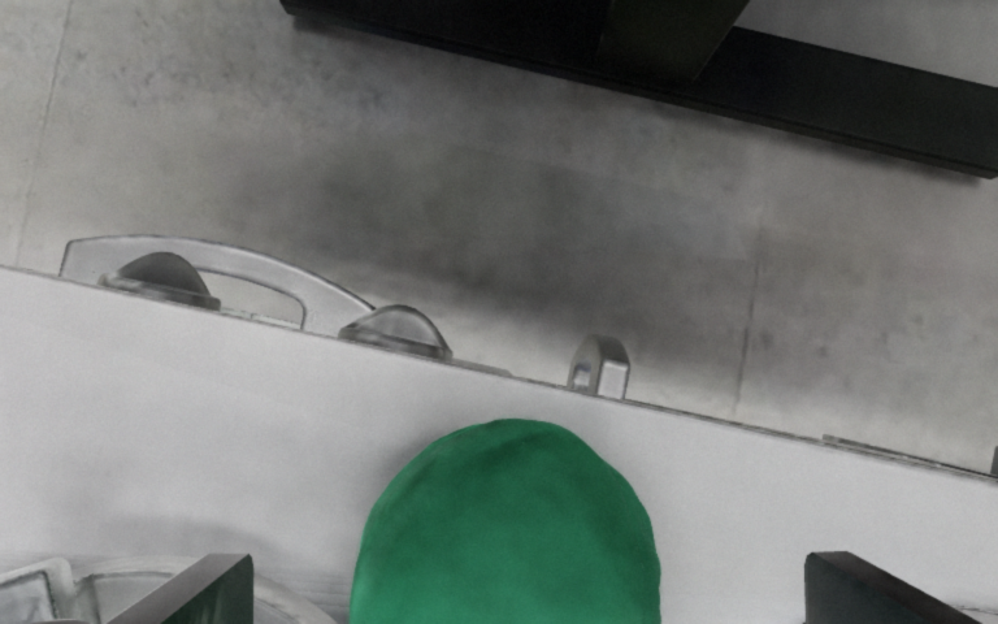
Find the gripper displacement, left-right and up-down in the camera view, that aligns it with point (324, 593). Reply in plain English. The planar move that aligns the end effector with point (324, 593) is 0.046 m to the left and 0.018 m down.
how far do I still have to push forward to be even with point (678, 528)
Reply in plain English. To be level with point (678, 528), the gripper must still advance 0.058 m.
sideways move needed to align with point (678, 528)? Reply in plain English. The left/right gap between the gripper fingers and point (678, 528) measures 0.040 m to the right.
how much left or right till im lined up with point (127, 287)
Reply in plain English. With respect to the gripper tips, the lateral displacement of point (127, 287) is 0.111 m to the left.
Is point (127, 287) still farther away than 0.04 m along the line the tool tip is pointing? Yes
